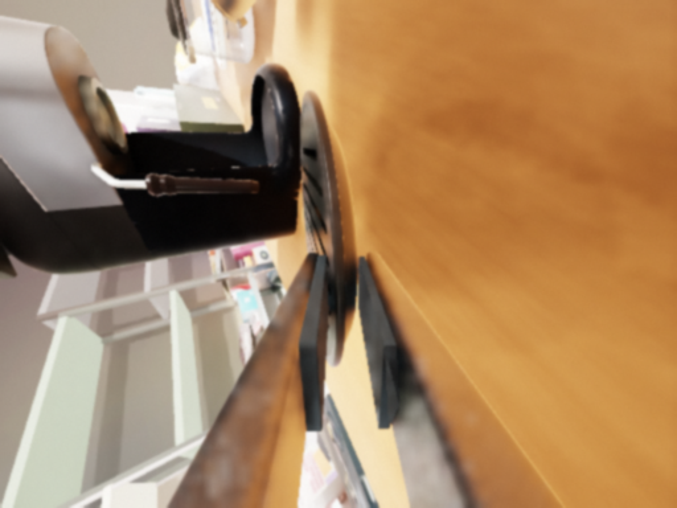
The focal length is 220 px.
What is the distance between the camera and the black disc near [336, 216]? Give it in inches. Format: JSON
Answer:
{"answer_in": 2.1}
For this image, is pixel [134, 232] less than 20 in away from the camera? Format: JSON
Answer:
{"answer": true}
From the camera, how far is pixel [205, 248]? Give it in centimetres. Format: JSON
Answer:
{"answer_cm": 29.1}
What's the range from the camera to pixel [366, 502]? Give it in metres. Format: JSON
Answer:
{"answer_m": 0.862}
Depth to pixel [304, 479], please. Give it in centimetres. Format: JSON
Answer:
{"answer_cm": 90.5}
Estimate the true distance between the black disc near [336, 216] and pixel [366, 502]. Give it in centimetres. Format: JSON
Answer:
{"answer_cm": 127.9}
